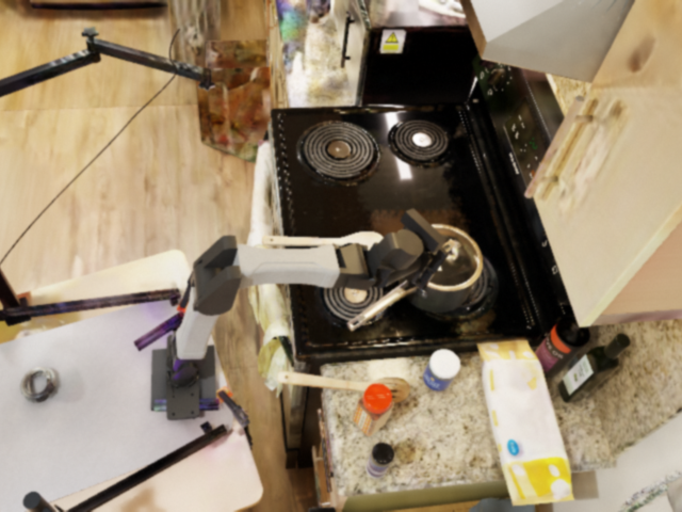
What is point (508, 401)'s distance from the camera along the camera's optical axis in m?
1.45

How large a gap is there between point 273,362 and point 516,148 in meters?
0.80

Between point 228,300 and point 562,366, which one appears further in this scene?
point 562,366

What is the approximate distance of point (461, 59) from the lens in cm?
188.9

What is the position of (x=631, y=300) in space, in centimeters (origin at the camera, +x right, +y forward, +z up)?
(39.0, 90.2, -5.9)

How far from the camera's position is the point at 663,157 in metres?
0.74

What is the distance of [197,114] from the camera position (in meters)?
3.08

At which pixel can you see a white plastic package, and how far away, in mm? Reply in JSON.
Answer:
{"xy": [513, 415], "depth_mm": 1429}

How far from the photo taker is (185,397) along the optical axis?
1.43m

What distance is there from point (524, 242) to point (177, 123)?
6.361ft

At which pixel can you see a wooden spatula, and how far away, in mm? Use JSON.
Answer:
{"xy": [405, 387], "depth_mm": 1488}

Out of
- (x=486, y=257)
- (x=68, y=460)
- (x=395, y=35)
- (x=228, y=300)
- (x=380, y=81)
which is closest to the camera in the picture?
(x=228, y=300)

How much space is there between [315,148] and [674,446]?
1.12 metres

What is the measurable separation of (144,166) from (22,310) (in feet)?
4.79

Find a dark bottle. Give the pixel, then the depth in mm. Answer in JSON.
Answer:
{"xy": [566, 349], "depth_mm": 1427}

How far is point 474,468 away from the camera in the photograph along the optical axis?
55.70 inches

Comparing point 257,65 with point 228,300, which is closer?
point 228,300

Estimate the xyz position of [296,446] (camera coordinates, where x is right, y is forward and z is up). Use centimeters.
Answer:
(-13.4, 200.9, -57.6)

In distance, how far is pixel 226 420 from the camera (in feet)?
4.72

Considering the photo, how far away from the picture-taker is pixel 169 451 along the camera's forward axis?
1390 mm
